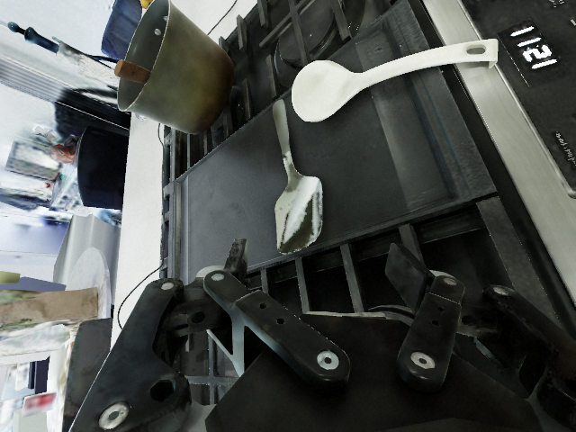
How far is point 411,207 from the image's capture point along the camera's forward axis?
0.771 feet

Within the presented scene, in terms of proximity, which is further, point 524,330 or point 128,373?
point 524,330

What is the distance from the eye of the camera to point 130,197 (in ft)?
2.631

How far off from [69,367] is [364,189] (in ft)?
3.235

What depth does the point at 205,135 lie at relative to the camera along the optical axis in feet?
1.637

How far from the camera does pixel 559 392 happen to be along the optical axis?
0.069m

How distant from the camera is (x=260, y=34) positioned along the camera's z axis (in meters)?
0.521

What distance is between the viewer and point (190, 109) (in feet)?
1.425

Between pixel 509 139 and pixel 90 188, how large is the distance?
1274 mm

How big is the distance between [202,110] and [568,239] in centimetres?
47.0

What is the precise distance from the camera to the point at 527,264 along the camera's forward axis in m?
0.173

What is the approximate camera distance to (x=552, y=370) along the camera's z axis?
74mm

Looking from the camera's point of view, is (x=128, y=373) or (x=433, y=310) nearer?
(x=128, y=373)

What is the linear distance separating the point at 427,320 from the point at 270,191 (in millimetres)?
289

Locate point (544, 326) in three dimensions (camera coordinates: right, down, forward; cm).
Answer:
(8.9, 3.8, 9.2)

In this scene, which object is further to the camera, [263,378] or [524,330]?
[524,330]

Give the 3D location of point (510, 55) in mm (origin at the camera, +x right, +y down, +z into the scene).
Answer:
(192, -138, 226)
